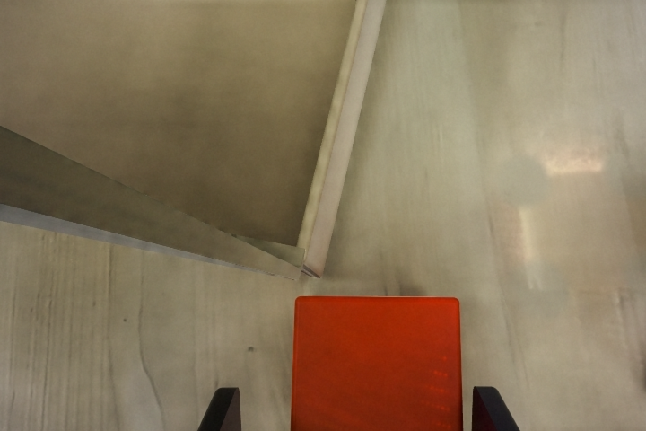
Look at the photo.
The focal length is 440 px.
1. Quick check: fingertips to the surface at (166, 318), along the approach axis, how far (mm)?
About 48 mm
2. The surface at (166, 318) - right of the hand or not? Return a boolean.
False
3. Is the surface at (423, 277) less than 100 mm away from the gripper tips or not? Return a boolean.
True
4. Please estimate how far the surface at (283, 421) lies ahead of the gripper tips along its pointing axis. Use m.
About 0.031 m
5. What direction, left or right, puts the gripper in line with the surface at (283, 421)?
Left
